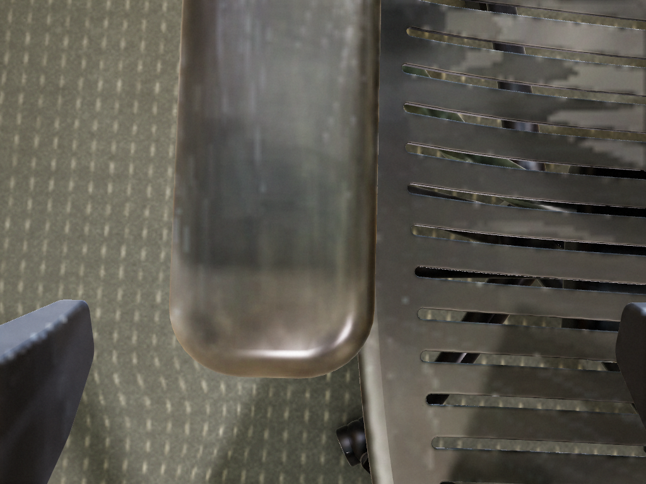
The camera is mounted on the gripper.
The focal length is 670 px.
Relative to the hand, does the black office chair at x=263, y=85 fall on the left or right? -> Left
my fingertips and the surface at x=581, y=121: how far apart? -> 39.0 cm
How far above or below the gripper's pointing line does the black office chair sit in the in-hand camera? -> Up 2.9 cm
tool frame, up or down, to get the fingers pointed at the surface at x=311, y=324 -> Down
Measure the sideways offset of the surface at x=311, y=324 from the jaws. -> Left 0.8 cm
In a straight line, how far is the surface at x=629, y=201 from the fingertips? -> 39.4 cm
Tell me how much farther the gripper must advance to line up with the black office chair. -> 7.2 cm
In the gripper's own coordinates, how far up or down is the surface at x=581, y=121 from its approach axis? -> Down 3.7 cm
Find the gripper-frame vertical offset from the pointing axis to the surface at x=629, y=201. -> Down 8.6 cm
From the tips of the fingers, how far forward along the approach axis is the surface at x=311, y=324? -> 4.9 cm
